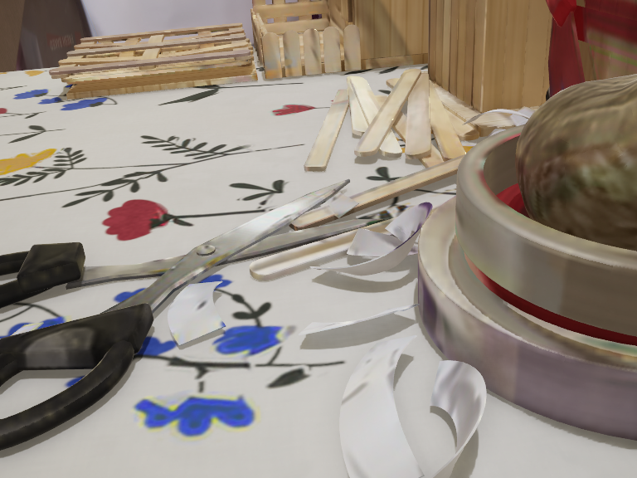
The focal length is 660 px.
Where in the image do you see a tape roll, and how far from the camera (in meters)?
[522,261], 0.117 meters

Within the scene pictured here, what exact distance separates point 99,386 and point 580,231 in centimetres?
10.1

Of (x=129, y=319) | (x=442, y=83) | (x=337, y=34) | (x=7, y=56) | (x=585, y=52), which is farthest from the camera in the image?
(x=7, y=56)

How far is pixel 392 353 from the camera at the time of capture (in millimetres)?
139

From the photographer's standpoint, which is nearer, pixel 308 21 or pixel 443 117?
pixel 443 117

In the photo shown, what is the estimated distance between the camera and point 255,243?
0.643ft

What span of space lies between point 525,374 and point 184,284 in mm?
93

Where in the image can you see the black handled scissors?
(83, 348)

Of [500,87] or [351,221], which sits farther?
[500,87]

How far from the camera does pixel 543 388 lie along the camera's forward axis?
12.4 centimetres

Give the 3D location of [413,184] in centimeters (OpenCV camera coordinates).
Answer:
(3.2, -1.8, 22.1)

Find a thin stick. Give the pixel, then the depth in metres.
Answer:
(264, 272), 0.179 metres

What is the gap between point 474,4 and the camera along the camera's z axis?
27.5 centimetres

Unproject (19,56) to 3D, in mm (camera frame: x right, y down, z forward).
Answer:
(-406, -248, 891)

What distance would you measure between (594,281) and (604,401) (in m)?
0.025

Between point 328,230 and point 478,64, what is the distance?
126 mm

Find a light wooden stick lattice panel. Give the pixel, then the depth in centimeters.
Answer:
(73, 60), 39.6 centimeters

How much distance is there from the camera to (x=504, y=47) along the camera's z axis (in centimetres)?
27.5

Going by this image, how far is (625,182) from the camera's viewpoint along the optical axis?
115mm

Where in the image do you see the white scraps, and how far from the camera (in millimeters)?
[519, 118], 272 millimeters

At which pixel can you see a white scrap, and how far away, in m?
[409, 222], 0.188 m

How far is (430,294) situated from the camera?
0.479ft

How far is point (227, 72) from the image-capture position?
392 mm
